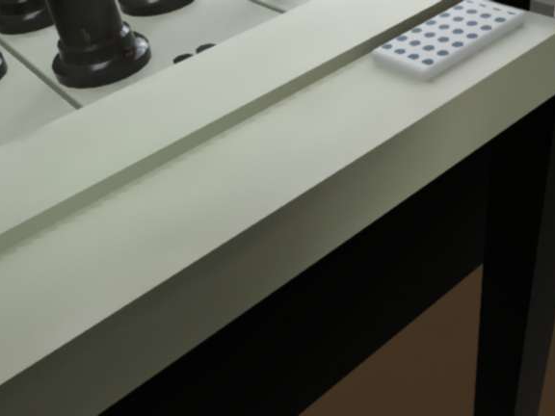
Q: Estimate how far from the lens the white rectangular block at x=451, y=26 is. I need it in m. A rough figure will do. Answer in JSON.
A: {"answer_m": 0.34}
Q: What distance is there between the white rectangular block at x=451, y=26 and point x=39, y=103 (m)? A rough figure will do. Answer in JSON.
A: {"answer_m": 0.24}
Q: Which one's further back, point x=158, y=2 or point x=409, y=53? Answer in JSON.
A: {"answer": "point x=158, y=2"}
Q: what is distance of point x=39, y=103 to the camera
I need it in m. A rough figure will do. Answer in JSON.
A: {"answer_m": 0.37}
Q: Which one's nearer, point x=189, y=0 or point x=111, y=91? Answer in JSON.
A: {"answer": "point x=111, y=91"}
